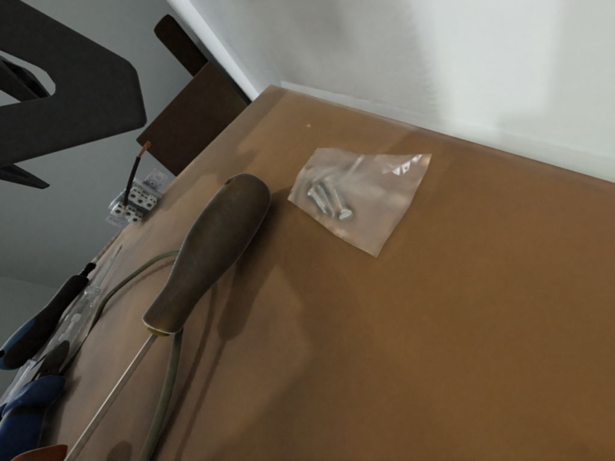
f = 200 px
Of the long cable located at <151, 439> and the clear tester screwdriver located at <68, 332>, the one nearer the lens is the long cable.
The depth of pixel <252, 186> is 99 mm.
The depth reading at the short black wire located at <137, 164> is 236 mm.
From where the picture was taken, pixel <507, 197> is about 55 mm away.
